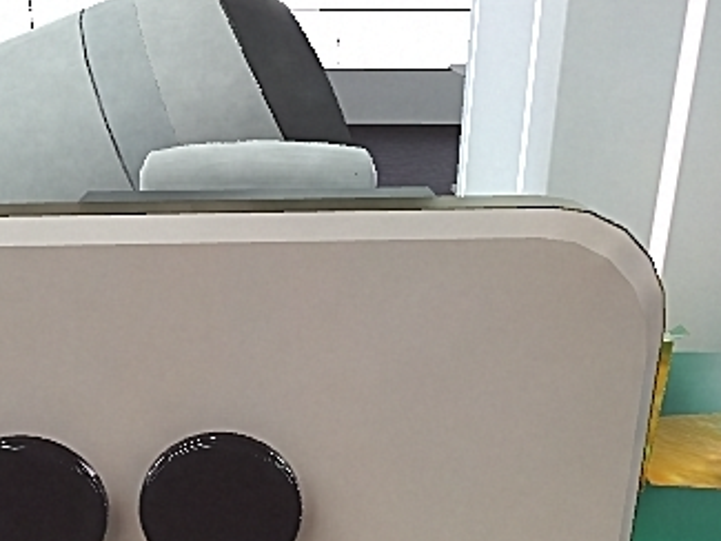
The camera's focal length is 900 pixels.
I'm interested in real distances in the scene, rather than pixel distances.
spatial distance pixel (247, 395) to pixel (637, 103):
86.6 centimetres
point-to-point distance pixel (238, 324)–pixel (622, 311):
3.3 centimetres
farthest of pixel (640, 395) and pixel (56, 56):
pixel (56, 56)
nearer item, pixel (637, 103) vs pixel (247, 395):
pixel (247, 395)
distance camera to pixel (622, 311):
8.1 centimetres
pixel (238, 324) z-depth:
7.7 centimetres
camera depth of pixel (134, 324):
7.6 centimetres
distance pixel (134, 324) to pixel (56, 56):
24.0 centimetres
